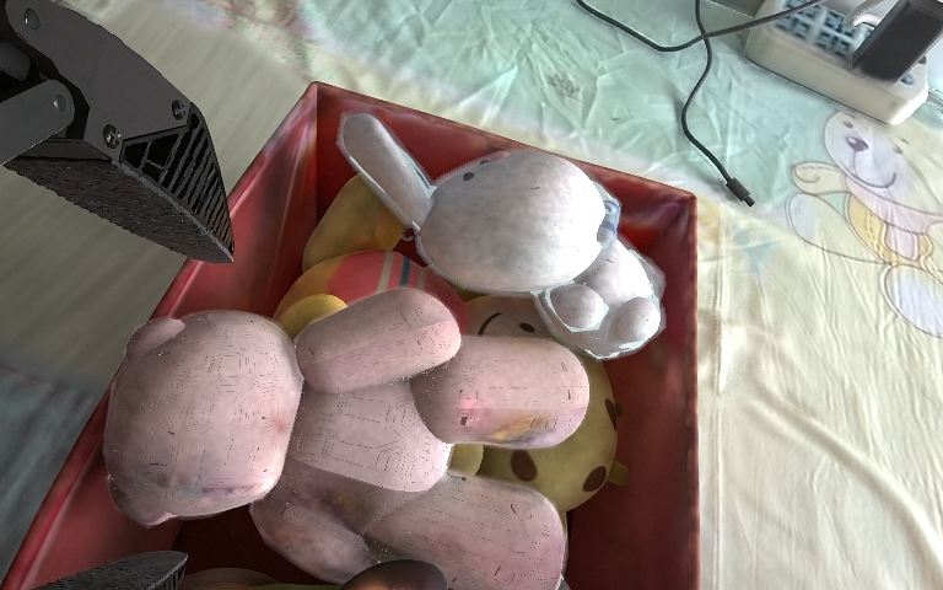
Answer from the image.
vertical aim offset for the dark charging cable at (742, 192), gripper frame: up: 6.6 inches
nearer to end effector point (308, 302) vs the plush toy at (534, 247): point (308, 302)
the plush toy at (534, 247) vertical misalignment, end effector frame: up: 2.1 inches
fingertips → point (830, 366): 15.5 inches
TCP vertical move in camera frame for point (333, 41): up
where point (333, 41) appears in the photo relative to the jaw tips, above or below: above
